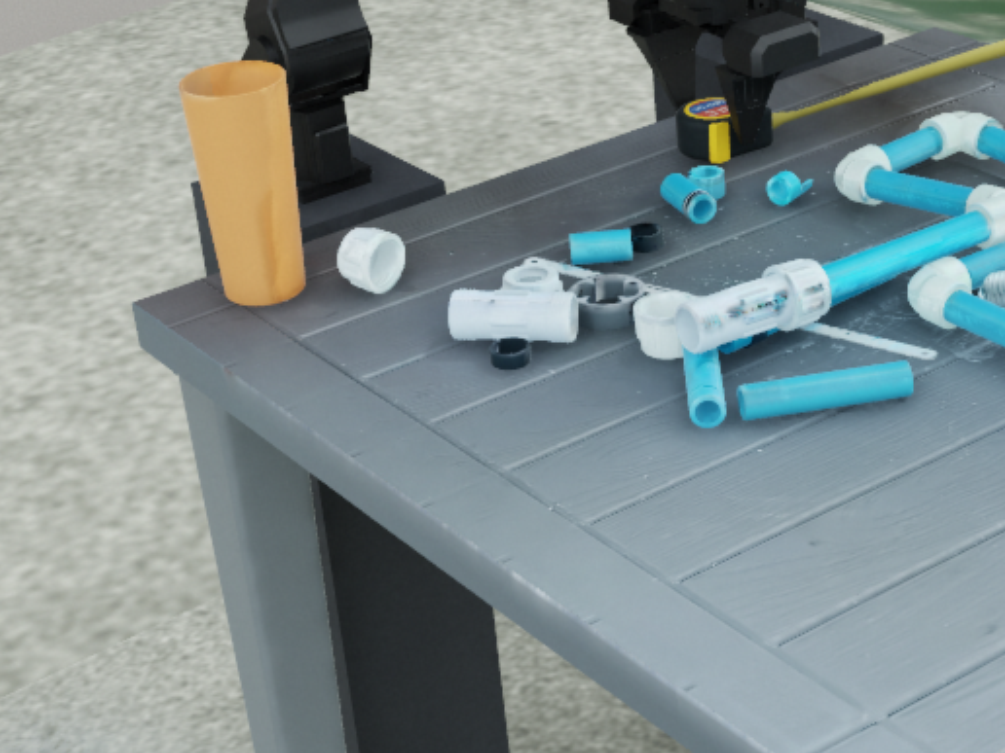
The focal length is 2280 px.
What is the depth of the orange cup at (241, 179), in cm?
149.5
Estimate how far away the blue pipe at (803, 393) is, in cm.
132.7
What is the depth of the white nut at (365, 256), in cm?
158.9
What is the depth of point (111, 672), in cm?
247.1
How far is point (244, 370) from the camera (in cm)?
144.1
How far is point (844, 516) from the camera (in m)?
1.23
